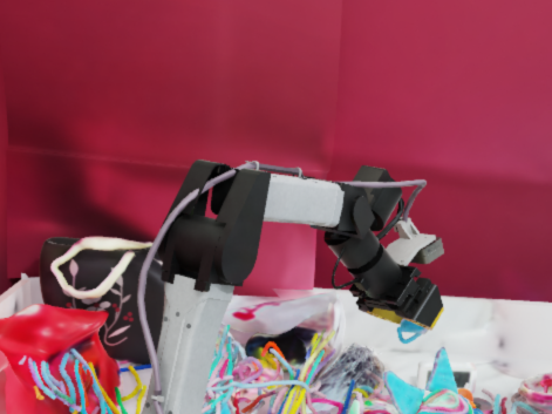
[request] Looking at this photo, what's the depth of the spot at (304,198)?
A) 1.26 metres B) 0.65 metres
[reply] A
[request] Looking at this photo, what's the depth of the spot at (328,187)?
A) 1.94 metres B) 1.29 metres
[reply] B
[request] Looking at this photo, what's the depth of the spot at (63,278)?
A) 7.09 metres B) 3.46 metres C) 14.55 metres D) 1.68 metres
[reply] D
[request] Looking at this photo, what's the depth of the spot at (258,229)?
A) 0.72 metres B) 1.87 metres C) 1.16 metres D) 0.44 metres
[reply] C
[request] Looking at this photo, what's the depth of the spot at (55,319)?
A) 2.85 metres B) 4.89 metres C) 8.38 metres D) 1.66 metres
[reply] D
